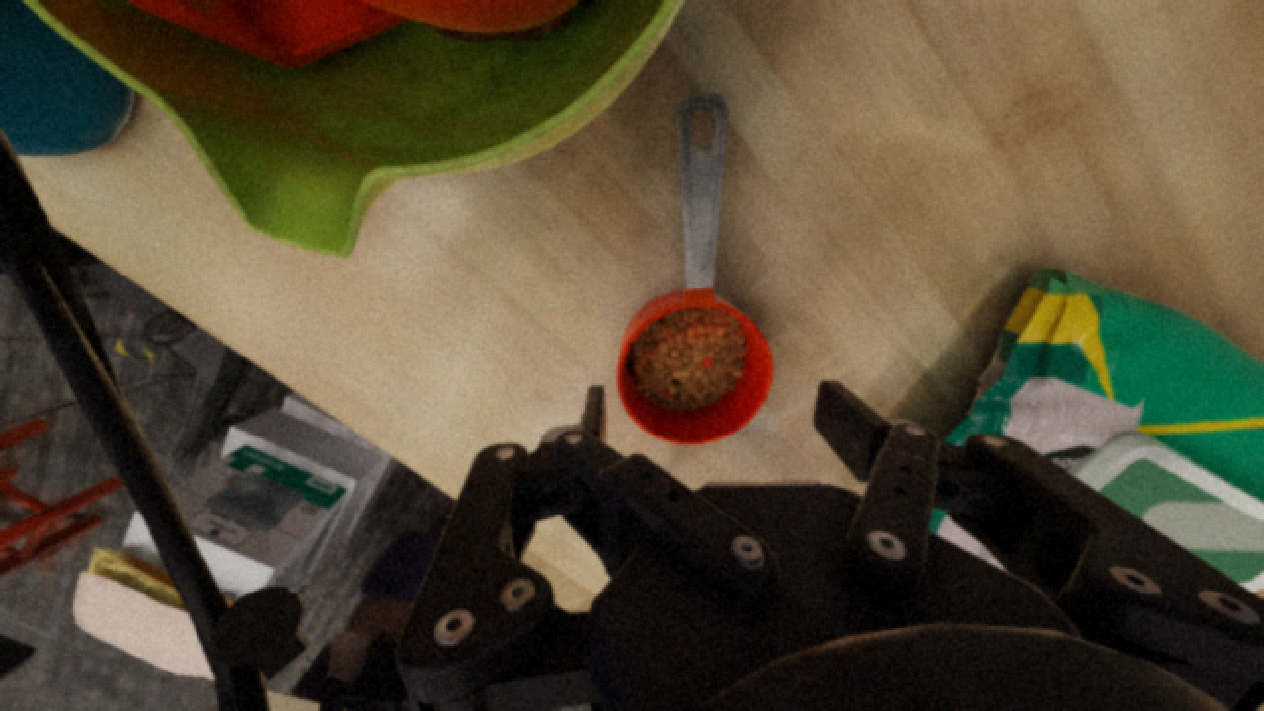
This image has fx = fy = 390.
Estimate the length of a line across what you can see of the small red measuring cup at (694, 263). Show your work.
Real size ≈ 15.7 cm
Opposite edges: (694, 93), (694, 444)
Size in the image = 444 - 93 = 351 px
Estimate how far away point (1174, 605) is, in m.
0.063
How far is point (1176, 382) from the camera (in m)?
0.186
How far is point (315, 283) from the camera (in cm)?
19.8
